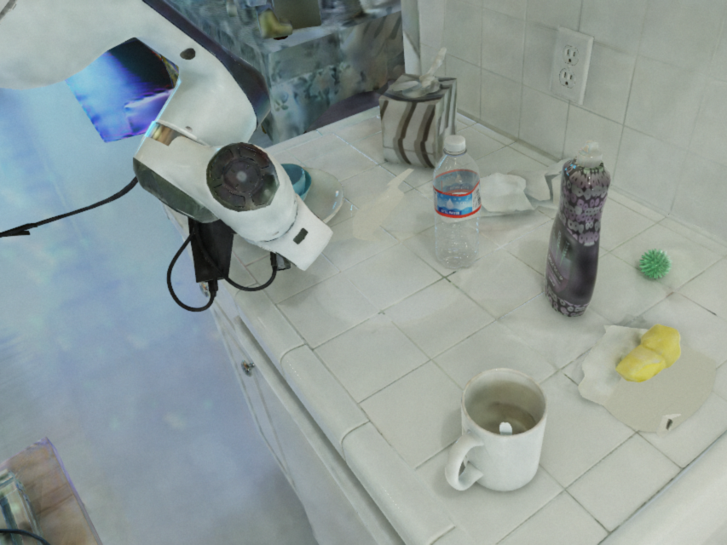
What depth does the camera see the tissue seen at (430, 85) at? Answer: 40.9 inches
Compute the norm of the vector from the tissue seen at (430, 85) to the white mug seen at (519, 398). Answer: 25.0 inches
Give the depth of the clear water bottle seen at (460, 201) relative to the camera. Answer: 31.0 inches
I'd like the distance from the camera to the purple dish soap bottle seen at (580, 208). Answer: 26.2 inches
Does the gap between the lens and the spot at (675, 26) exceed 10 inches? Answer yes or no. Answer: Yes
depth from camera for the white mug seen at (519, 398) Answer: 24.1 inches
